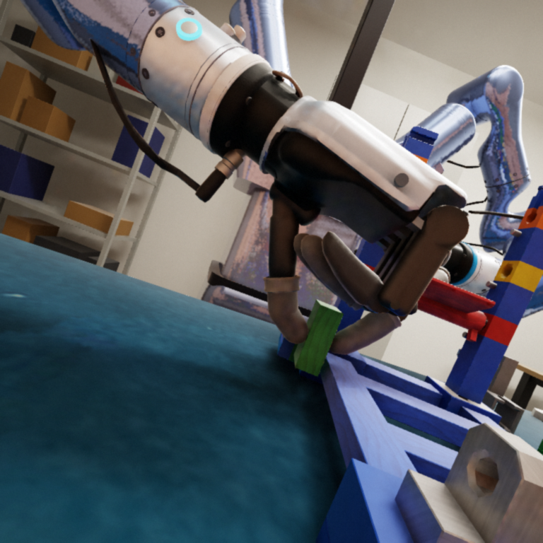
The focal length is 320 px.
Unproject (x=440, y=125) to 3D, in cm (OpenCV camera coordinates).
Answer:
(27.7, -24.0, 52.6)

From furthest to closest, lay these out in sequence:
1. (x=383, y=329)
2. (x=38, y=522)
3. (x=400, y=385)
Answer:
(x=400, y=385), (x=383, y=329), (x=38, y=522)

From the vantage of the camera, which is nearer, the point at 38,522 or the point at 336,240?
the point at 38,522

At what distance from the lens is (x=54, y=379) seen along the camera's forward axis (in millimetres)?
129

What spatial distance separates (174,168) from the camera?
0.621 feet

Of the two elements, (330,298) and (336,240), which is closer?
(336,240)

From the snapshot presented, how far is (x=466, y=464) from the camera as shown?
82mm

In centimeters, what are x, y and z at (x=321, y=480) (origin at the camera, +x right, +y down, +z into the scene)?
(2.1, 8.7, 13.4)

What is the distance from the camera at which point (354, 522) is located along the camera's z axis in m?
0.083

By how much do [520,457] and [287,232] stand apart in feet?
0.506

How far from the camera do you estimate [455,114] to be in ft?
1.735

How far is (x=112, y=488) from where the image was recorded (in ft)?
0.303

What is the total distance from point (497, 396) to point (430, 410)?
0.199 meters

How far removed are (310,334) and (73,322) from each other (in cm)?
14.1

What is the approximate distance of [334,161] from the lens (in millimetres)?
148

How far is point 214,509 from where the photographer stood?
0.099m

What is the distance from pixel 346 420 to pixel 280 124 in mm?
145
